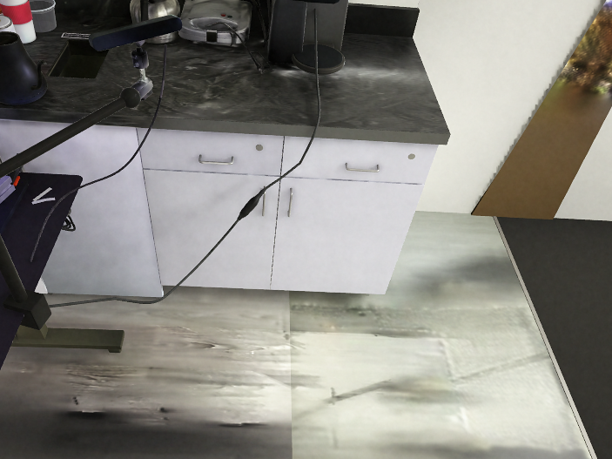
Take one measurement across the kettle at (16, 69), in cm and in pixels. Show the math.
Physical size ≈ 18.7 cm
Opposite edges: (11, 31), (21, 104)
Size in the image = √((21 − 11)² + (104 − 31)²) = 74 px
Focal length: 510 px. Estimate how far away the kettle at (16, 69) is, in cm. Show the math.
Depth = focal length × physical size / size in the image = 510 × 18.7 / 74 = 128.9 cm
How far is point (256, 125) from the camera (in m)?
1.429
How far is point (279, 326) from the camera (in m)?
2.001
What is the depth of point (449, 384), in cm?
187.9
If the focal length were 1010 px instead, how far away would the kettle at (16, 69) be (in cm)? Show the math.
Depth = focal length × physical size / size in the image = 1010 × 18.7 / 74 = 255.2 cm
